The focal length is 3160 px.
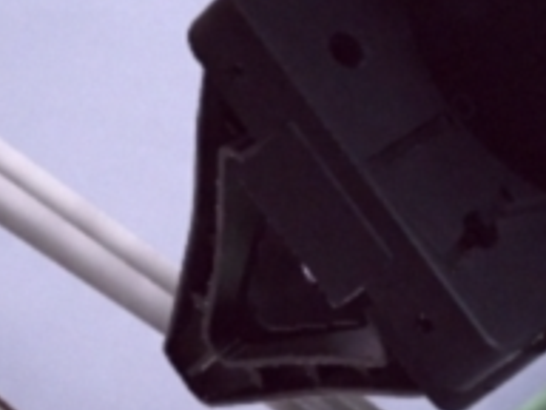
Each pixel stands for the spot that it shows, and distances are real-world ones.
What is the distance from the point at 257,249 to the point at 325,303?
0.023 m

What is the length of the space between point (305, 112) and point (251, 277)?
0.085 m

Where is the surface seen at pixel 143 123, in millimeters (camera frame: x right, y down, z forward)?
(-30, -19, 742)

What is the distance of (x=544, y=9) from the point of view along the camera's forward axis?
0.424 meters

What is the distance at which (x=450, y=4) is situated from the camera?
0.437 m

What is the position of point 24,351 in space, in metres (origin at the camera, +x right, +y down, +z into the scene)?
(-0.053, 0.031, 0.675)

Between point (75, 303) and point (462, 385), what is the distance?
266 millimetres

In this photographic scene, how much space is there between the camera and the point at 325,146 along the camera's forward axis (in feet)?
1.404

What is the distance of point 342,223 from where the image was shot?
0.431 metres

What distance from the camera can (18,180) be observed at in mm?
548

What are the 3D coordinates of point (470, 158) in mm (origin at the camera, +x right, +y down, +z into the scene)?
(27, -6, 438)

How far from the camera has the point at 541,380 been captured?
69.0 cm

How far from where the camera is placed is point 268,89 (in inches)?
16.95

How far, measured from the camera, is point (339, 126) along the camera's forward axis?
0.428m

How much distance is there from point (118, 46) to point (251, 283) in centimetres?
26.1

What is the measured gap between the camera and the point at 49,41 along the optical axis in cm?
76.2
